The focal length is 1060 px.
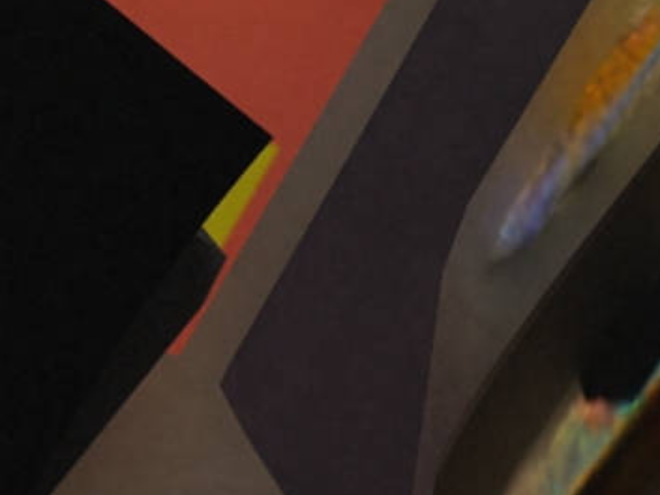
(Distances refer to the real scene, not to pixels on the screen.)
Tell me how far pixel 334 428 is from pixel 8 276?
21.9cm

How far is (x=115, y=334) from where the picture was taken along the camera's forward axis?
0.018m

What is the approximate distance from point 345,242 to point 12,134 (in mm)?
198

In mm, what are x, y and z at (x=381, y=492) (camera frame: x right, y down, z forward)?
(12, 58, 254)

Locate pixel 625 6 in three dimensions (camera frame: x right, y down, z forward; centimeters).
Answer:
(4.7, -3.8, 16.6)

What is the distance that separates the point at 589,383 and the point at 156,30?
0.343 ft

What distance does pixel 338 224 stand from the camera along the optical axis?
227mm

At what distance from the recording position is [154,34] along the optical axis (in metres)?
0.201

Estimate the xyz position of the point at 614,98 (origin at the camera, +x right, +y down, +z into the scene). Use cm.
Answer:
(4.5, -2.4, 16.5)

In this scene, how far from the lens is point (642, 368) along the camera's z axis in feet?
0.496

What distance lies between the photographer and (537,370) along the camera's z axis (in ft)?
0.527

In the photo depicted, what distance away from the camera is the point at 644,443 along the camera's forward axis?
0.508ft

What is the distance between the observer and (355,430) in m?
0.240

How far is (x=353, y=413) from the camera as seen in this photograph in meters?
0.237

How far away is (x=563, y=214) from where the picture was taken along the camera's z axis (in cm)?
17.1
